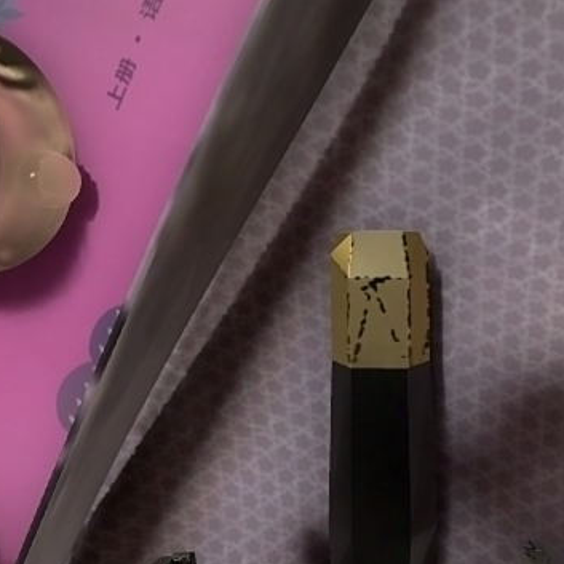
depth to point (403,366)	114 mm
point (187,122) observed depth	115 mm
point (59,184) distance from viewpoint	113 mm
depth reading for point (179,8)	112 mm
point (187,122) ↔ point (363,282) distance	42 mm
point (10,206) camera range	113 mm
